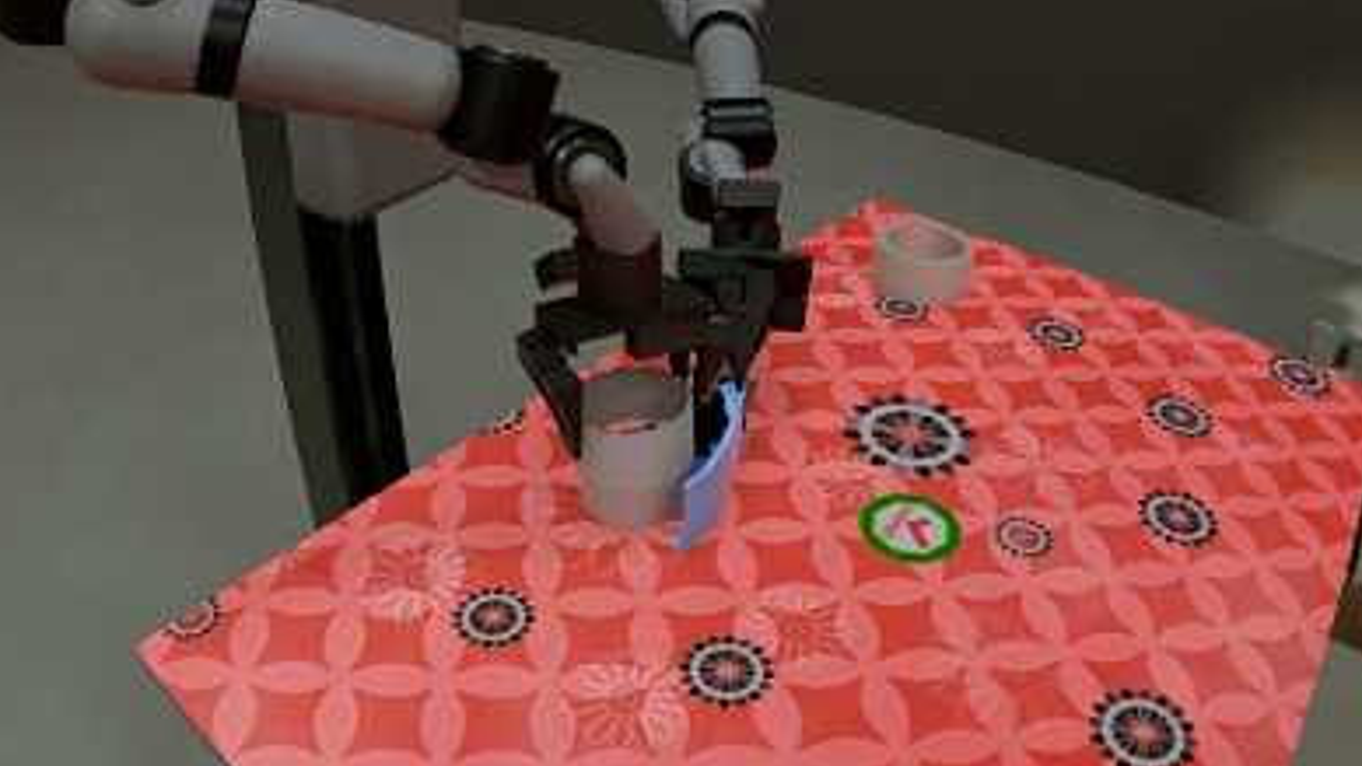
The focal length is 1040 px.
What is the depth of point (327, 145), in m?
0.86
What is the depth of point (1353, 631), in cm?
162.2
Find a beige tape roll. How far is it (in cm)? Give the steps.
Location: (905, 246)
Endpoints: (871, 262), (973, 262)
Size in pixels = 973 - 871 = 102 px
True size ~ 10.0 cm
Depth = focal length * true size / size in pixels = 1040 * 10.0 / 102 = 102.0 cm
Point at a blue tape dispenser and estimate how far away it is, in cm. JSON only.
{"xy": [702, 477], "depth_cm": 67.7}
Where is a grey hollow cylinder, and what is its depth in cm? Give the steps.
Location: (600, 459)
Endpoints: (582, 428), (693, 428)
Size in pixels = 693 - 582 = 111 px
True size ~ 7.3 cm
Depth = focal length * true size / size in pixels = 1040 * 7.3 / 111 = 68.4 cm
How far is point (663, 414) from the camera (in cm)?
74.4
